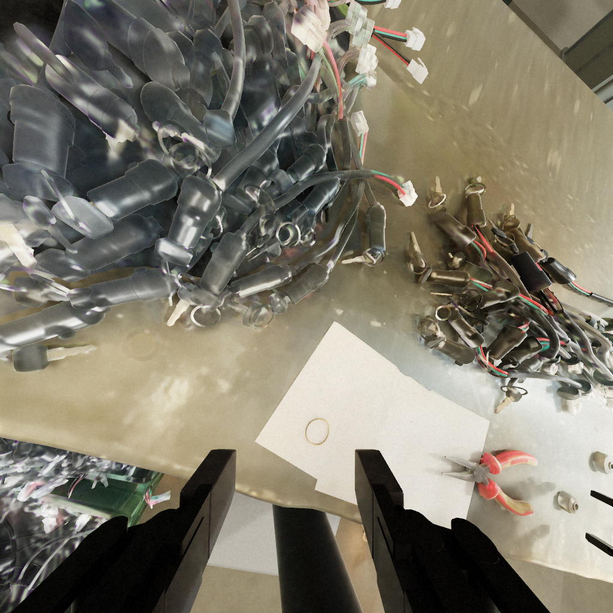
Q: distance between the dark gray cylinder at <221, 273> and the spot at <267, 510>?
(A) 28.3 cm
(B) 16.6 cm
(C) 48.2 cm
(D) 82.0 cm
D
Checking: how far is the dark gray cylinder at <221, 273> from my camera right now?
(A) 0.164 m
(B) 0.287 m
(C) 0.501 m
A
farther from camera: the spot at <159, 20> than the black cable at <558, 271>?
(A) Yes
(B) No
B
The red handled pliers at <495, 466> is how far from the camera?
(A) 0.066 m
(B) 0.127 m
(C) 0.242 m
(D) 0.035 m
C
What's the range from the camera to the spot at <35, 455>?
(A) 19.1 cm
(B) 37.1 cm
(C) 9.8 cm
B
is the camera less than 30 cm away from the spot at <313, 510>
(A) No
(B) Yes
A
